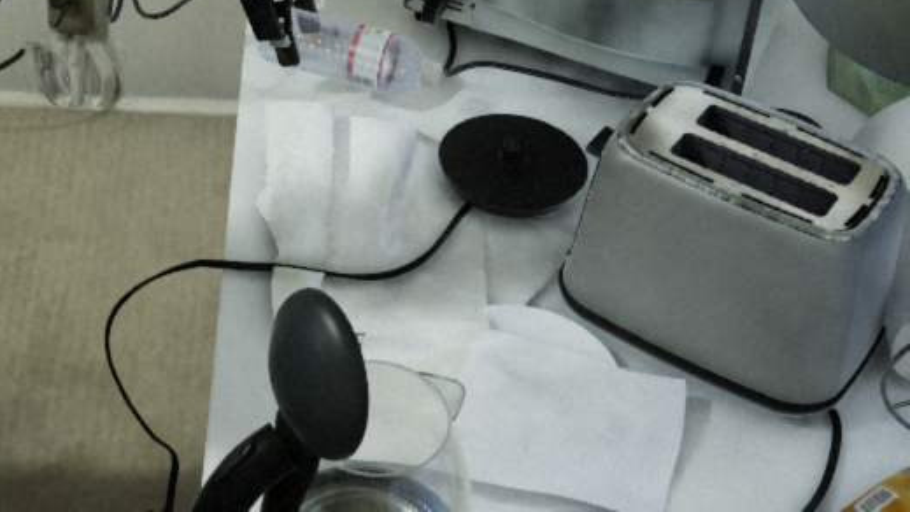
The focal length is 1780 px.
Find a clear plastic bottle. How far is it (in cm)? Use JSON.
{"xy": [334, 37], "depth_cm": 175.1}
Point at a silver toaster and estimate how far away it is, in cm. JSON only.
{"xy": [705, 197], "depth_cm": 140.9}
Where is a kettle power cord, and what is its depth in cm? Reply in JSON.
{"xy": [170, 498], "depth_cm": 175.2}
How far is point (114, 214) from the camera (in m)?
2.78
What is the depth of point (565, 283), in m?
1.55
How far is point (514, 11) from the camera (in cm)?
180.2
